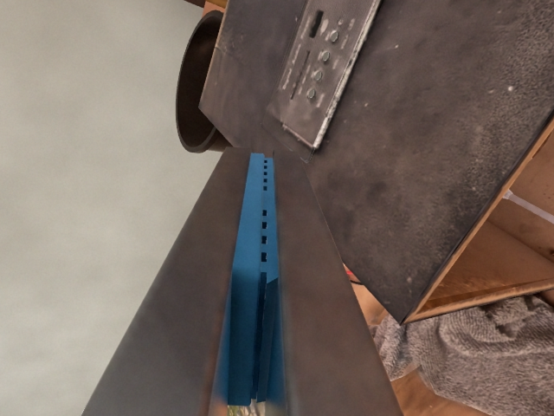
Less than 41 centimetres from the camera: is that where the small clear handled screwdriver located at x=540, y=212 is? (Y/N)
Y
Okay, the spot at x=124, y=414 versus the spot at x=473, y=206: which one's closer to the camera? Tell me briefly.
Closer: the spot at x=124, y=414
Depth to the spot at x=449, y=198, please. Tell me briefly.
The depth is 12.5 centimetres.
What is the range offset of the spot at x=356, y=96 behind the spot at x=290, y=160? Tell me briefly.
Roughly 9.1 centimetres farther from the camera.
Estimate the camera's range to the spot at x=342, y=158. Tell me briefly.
The spot at x=342, y=158 sits about 16.8 centimetres away.
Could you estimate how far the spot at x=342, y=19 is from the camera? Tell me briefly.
That's 16.9 centimetres.
